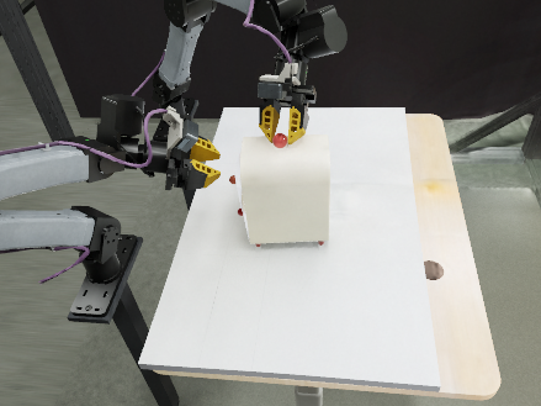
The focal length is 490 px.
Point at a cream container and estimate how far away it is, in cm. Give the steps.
Pixel: (290, 191)
Edges: (238, 190), (330, 190)
Size in the image = 330 − 238 = 92 px
Actual size ≈ 16.6 cm
Depth = focal length × actual size / size in the image = 490 × 16.6 / 92 = 88.4 cm
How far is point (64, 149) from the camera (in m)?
0.759
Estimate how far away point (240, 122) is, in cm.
132.6
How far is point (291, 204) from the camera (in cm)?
90.0
